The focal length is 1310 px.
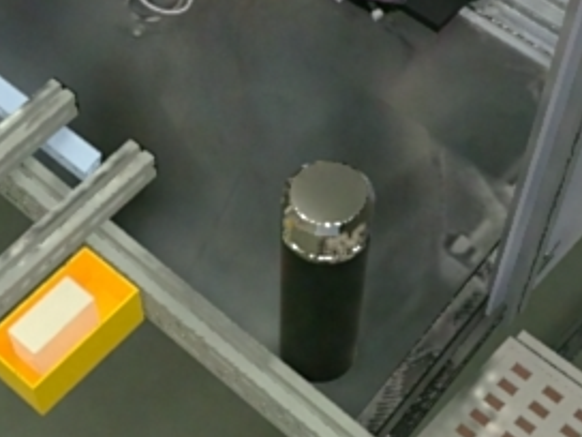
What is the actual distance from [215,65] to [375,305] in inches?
12.18

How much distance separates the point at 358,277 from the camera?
995 mm

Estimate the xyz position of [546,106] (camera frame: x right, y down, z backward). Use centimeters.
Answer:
(17.8, -7.8, -95.2)

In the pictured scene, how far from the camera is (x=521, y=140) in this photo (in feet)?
4.159

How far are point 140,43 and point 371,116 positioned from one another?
0.808ft

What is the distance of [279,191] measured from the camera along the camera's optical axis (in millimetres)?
1234

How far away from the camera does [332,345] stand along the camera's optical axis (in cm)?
106.9

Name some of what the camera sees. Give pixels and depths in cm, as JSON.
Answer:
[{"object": "black flask", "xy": [326, 352], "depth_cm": 107.7}]

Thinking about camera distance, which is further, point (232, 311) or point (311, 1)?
point (311, 1)

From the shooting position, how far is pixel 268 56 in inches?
51.98

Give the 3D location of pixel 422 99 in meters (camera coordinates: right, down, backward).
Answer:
(0.125, -0.113, -1.293)

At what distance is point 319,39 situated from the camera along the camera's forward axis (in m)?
1.332

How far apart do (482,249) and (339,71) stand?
0.238 m

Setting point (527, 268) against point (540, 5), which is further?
point (540, 5)

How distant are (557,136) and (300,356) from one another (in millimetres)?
279

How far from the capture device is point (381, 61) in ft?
4.323

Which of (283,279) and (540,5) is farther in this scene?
(540,5)

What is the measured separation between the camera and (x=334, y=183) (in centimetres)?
94.1
